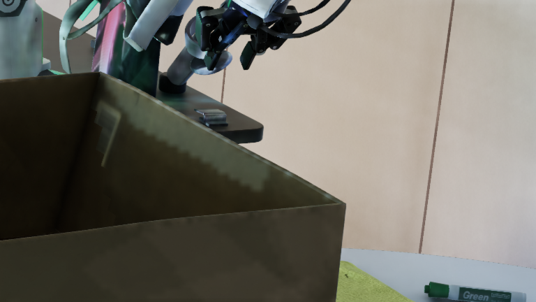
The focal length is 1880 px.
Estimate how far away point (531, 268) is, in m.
2.372
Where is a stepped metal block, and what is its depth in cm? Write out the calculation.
Location: (212, 117)
Edges: (199, 117), (225, 117)
Span in pixels = 225 − 199 = 26 px
True span ≈ 3.6 cm
Distance = focal length × true span / span in pixels = 1880 × 3.6 / 26 = 260.3 cm
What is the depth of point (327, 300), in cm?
170.6
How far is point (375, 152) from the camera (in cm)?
432.9
